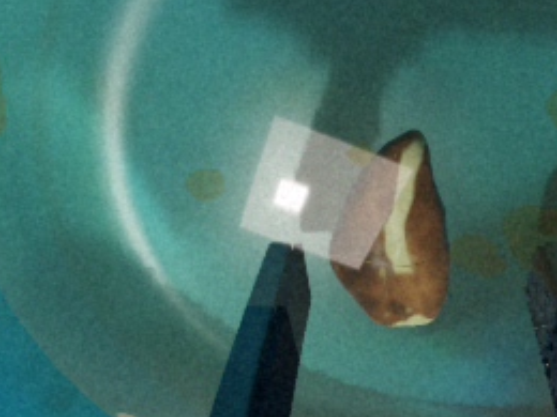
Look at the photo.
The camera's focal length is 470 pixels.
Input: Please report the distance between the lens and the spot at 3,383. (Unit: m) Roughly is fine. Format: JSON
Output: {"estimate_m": 0.13}
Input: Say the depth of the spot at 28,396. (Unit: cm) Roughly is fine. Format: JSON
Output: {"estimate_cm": 14}
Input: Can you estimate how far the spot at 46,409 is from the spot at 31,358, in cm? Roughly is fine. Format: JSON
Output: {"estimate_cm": 2}
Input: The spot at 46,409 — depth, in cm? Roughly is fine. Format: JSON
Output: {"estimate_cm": 14}
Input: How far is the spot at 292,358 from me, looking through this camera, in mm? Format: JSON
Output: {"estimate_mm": 107}
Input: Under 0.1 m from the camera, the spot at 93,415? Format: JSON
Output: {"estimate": false}
